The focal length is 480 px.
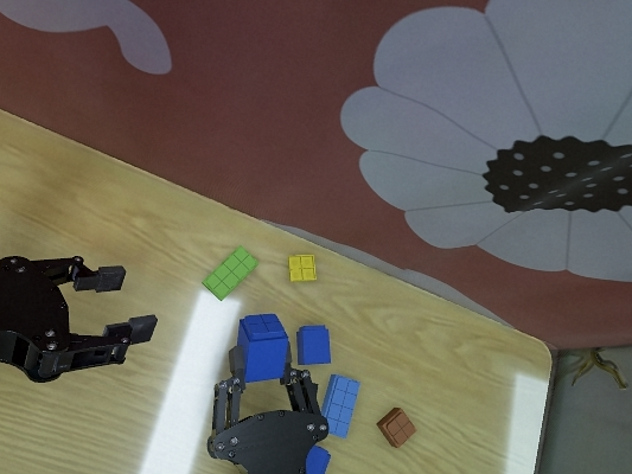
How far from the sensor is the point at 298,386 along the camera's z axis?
38.2cm

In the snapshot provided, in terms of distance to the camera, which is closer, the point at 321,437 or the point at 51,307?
the point at 51,307

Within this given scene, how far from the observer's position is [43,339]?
0.274 m

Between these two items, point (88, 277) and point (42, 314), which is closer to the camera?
point (42, 314)

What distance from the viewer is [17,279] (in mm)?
304

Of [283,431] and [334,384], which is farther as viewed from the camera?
[334,384]

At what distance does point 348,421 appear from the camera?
1.774ft

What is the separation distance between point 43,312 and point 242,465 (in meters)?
0.170

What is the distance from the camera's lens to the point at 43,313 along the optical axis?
0.952ft

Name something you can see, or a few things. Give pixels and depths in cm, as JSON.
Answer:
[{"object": "green long plate", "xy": [218, 286], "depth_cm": 55.5}, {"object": "long blue brick", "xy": [345, 392], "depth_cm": 54.8}, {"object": "brown square brick", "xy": [394, 427], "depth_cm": 55.2}, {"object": "yellow square plate", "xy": [299, 268], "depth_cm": 58.6}, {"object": "dark blue brick", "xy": [266, 365], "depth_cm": 37.5}]

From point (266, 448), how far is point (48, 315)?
6.93 inches

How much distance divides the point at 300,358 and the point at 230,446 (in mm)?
213

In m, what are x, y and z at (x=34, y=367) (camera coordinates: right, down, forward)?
(-0.164, 0.077, 0.282)

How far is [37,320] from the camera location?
284 millimetres

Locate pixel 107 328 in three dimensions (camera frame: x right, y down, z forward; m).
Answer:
(-0.134, 0.059, 0.311)

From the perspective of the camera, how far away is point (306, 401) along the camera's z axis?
392mm

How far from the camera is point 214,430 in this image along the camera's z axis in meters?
0.356
